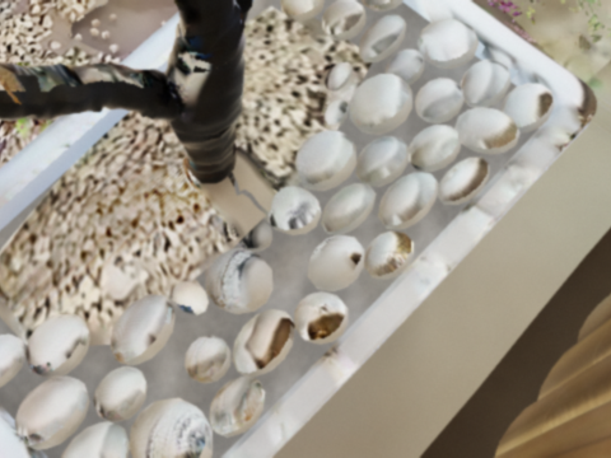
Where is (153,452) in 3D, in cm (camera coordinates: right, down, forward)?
(-4.9, 7.2, 29.8)

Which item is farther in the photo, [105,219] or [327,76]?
[327,76]

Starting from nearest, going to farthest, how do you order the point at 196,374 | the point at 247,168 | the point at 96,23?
the point at 196,374, the point at 247,168, the point at 96,23

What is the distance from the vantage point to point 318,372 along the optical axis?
0.322 meters

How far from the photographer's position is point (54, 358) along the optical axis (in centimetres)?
31.3

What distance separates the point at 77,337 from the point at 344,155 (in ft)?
0.374

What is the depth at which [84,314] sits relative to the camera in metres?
0.330

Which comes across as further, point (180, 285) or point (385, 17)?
point (385, 17)

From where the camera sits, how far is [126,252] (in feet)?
1.097

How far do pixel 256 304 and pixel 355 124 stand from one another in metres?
0.082

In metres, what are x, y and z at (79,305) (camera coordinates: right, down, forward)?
(-0.081, 0.028, 0.331)

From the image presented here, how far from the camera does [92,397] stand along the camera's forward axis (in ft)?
1.075

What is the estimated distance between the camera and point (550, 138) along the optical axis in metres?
0.351

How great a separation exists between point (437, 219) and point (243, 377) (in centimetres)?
9.5

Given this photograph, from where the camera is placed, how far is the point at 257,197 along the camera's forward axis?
337 millimetres

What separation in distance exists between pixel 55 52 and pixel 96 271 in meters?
0.195

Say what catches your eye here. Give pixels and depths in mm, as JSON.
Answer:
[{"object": "white pebble", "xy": [115, 405], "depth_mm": 310}]

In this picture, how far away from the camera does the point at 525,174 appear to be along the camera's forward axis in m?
0.346
